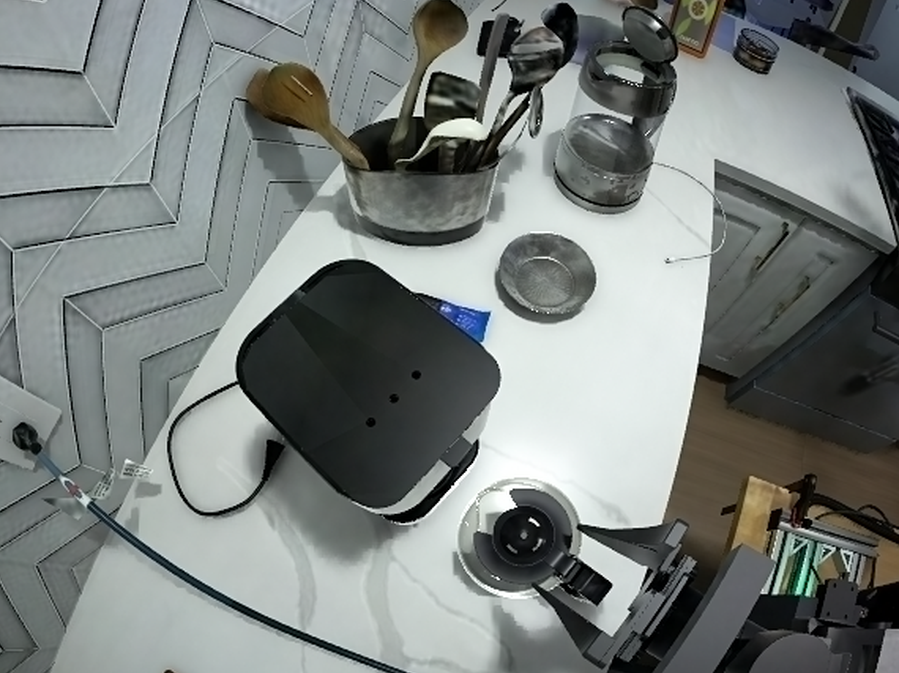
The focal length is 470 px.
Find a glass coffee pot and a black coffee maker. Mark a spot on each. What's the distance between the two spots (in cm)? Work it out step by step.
Glass coffee pot: pixel (518, 524), depth ≈ 39.7 cm
Black coffee maker: pixel (333, 355), depth ≈ 31.9 cm
Offset in the image plane ≈ 22.0 cm
Depth offset = 39.7 - 31.9 = 7.8 cm
Distance = √(offset in the image plane² + depth offset²) = √(22.0² + 7.8²) = 23.3 cm
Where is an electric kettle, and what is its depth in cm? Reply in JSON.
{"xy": [609, 169], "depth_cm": 61.6}
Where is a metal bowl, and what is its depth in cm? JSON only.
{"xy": [548, 271], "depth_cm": 64.5}
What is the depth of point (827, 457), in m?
1.291
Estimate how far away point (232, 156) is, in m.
0.522
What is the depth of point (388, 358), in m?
0.317
